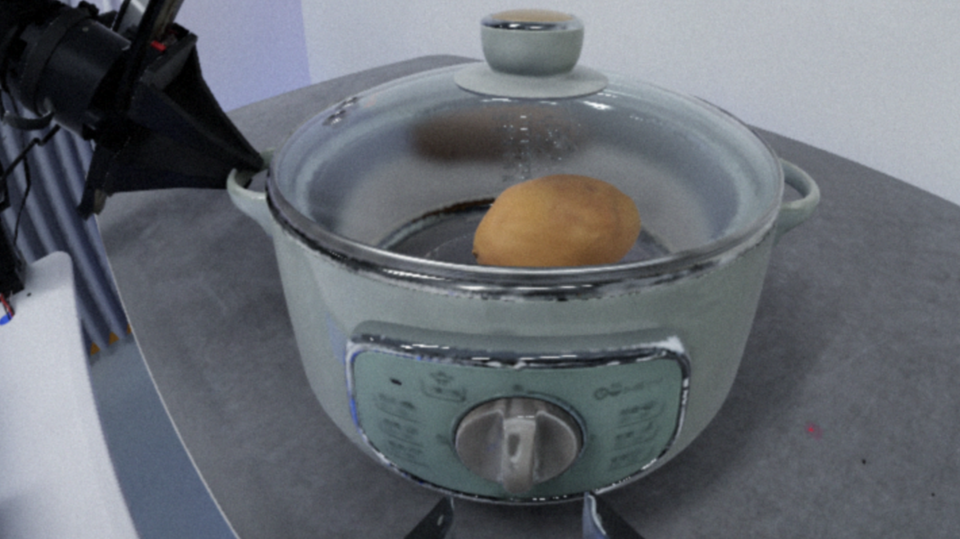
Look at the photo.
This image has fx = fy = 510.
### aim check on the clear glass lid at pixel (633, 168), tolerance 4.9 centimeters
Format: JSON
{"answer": false}

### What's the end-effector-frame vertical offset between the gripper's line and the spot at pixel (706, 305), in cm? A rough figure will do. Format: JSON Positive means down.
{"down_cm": -5}

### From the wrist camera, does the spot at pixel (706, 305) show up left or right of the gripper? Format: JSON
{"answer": "right"}

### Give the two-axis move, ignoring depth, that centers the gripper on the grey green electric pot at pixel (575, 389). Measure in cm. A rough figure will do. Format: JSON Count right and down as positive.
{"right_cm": 2, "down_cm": -3}

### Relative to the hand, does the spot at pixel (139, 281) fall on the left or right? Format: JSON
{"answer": "left"}

